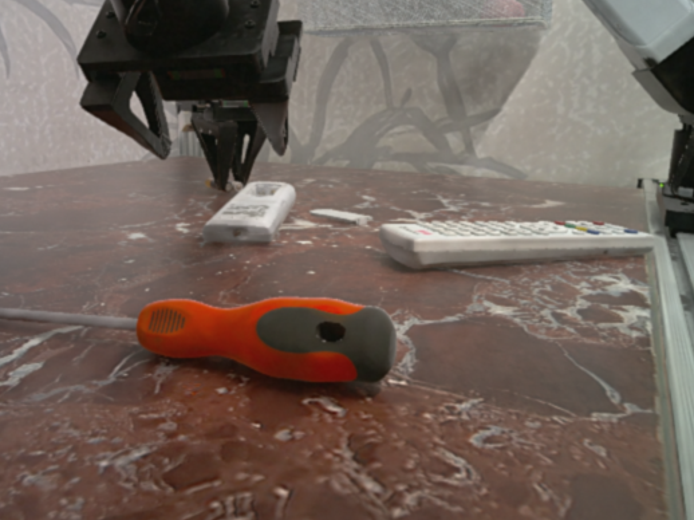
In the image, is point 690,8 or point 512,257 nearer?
point 512,257

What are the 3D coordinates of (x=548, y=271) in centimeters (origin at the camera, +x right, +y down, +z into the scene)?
(12.2, 0.7, 41.4)

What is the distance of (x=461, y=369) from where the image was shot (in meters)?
0.260

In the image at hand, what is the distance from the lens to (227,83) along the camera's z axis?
33.8 cm

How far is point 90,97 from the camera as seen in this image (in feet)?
1.184

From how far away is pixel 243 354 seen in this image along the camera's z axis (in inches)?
9.34

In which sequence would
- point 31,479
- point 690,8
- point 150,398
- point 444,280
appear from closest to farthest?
1. point 31,479
2. point 150,398
3. point 444,280
4. point 690,8

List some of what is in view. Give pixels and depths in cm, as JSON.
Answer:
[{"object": "white remote control", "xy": [421, 241], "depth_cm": 39.2}, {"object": "mesh basket", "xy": [487, 24], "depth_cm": 85.5}]

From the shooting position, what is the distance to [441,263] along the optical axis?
402mm

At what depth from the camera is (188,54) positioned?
12.90 inches

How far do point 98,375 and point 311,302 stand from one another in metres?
0.083

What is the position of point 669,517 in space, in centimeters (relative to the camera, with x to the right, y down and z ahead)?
(8.0, 6.4, 17.5)

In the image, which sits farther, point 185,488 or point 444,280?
point 444,280

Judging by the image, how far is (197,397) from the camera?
0.736 feet

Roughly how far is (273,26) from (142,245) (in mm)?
178

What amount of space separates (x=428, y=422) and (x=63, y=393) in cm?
12.4

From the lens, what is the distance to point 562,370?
10.36 inches

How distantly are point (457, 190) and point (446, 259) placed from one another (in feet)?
1.259
